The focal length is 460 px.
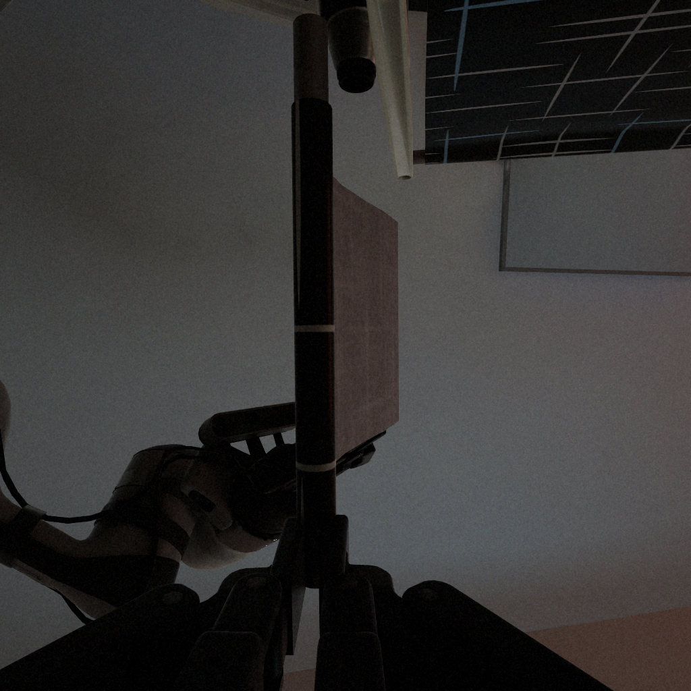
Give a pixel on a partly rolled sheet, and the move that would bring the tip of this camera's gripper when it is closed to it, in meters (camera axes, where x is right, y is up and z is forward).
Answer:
(326, 306), offset (0.003, 0.080, -0.012)

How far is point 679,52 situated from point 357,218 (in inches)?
7.60

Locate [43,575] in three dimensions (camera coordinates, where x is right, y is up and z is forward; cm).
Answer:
(-28.1, -21.4, 43.0)

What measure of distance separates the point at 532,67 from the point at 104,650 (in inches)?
12.29

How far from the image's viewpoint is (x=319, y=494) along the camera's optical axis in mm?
145

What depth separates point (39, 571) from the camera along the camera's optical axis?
1.385 feet

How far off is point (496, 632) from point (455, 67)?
0.270 meters

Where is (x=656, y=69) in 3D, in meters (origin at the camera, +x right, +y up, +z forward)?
(0.176, 0.157, 0.262)

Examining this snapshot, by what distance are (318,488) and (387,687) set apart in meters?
0.056

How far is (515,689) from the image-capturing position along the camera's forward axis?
8.1cm

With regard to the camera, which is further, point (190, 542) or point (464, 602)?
point (190, 542)

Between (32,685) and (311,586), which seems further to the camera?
(311,586)

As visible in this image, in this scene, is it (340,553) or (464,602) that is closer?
(464,602)

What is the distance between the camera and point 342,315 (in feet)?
0.746

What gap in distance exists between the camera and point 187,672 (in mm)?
79

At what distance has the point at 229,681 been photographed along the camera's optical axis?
7.7cm

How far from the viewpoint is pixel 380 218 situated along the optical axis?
273 millimetres

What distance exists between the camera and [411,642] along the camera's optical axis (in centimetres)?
9.9
